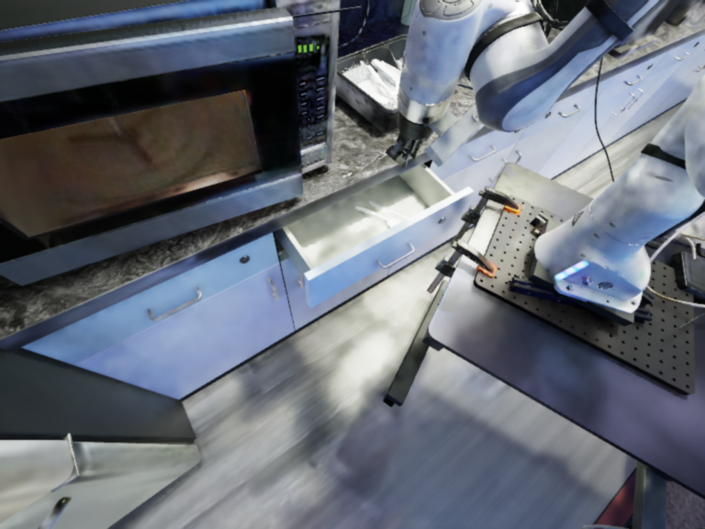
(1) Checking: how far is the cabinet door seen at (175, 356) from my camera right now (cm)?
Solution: Roughly 89.0 cm.
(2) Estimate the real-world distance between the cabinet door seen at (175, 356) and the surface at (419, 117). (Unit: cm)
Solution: Roughly 87.5 cm.
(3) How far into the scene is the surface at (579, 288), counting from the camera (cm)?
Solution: Roughly 63.7 cm.
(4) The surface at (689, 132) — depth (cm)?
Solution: Roughly 41.0 cm.
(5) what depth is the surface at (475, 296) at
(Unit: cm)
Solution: Roughly 68.4 cm.
